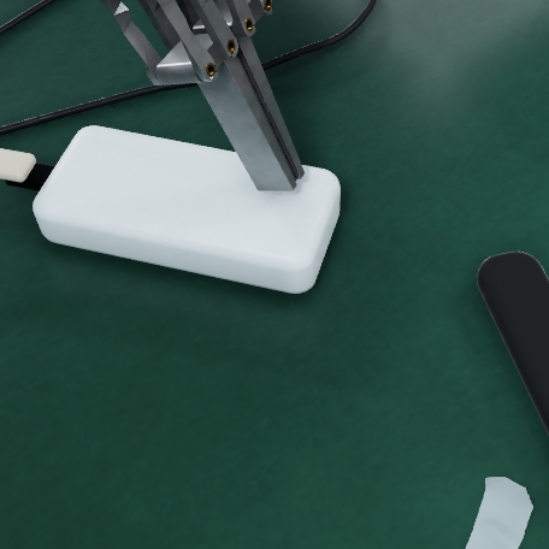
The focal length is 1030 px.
Looking through the camera, the translucent whitish strip @ column 503, row 513 is about forty-two centimetres away.
distance from the translucent whitish strip @ column 503, row 513 to the surface at column 175, row 21 is roughly twenty-four centimetres
Comparing how far the surface at column 311, row 123 and the surface at column 47, row 434 are from the camera, the farther is the surface at column 311, row 123.
Relative to the camera, the surface at column 381, row 336 sits at a depth of forty-nine centimetres.
